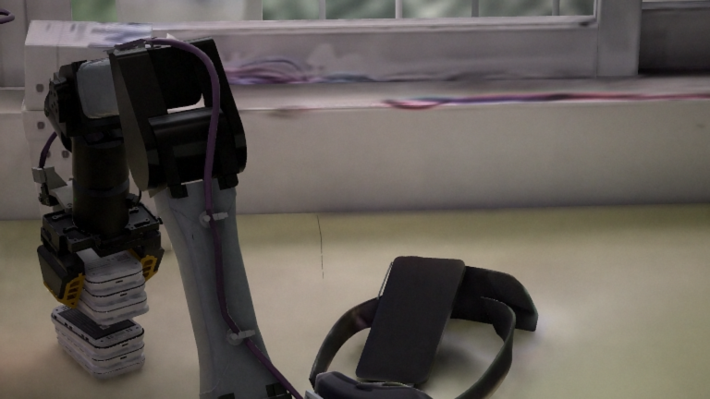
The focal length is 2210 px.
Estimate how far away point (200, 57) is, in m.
1.902
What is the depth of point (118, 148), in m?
2.158
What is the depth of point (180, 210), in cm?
188.3
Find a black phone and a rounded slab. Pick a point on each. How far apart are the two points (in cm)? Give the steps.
Black phone: pixel (413, 356), depth ≈ 225.2 cm
Rounded slab: pixel (111, 289), depth ≈ 222.1 cm
Offset across the image ≈ 31.3 cm
Depth offset = 225.2 − 222.1 = 3.1 cm
Straight-line distance = √(offset across the image² + depth offset²) = √(31.3² + 3.1²) = 31.5 cm
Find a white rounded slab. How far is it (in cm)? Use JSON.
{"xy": [121, 318], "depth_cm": 223.6}
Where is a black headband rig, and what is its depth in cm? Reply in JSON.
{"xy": [482, 303], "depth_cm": 234.0}
